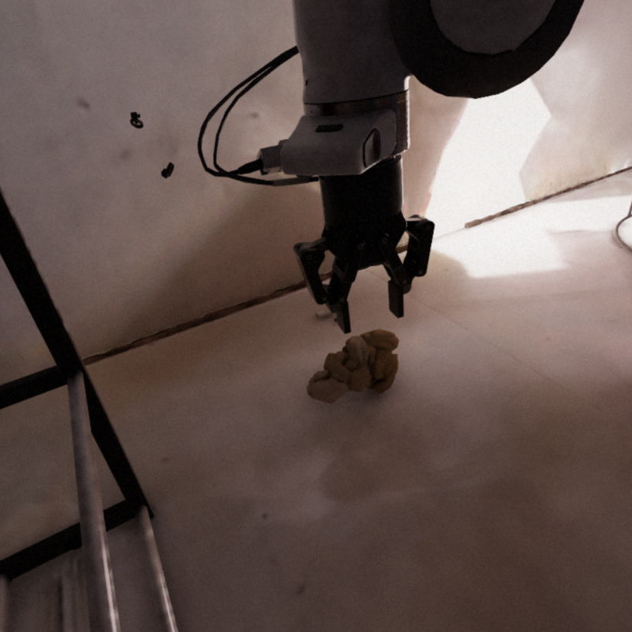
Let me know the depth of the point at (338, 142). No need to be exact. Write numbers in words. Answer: thirty-one centimetres
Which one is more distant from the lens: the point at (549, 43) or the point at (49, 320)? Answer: the point at (49, 320)
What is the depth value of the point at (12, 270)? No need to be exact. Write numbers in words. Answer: twenty-nine centimetres
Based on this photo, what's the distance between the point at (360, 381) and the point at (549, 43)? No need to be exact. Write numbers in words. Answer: thirty-eight centimetres
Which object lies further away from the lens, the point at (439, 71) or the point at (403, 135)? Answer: the point at (403, 135)
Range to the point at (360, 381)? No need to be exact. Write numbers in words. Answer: fifty-two centimetres
